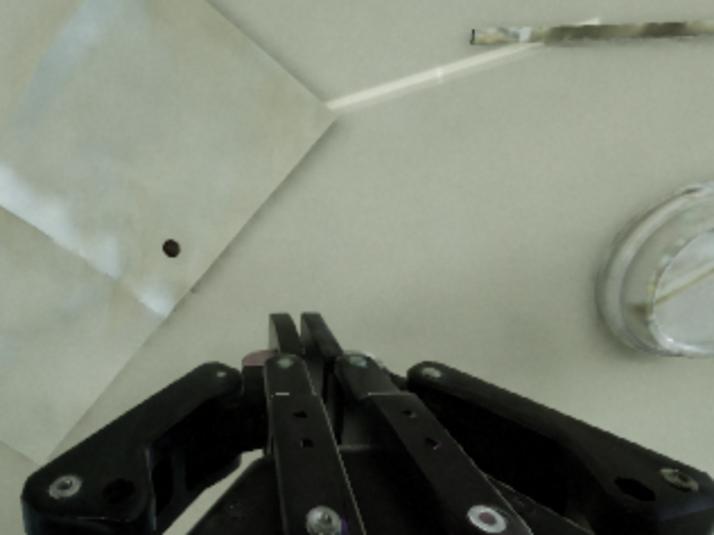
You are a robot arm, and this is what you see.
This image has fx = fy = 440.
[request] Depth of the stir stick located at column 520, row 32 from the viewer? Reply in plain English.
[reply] I'd estimate 21.6 cm.
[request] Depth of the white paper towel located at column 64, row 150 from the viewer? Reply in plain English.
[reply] I'd estimate 16.5 cm.
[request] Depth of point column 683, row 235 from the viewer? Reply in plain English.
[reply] I'd estimate 25.8 cm.
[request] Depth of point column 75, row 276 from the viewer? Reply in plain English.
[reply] I'd estimate 18.7 cm.
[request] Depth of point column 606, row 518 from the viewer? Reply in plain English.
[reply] I'd estimate 9.8 cm.
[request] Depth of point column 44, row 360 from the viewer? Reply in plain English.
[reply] I'd estimate 19.9 cm.
